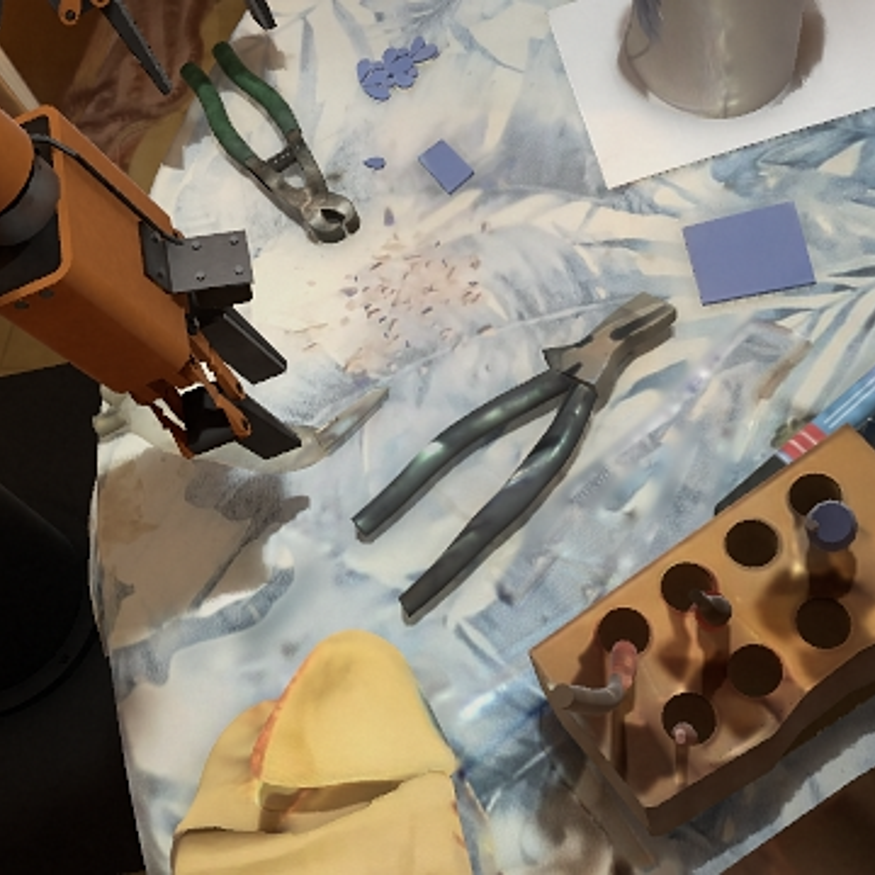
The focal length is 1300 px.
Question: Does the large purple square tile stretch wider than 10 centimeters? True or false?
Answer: false

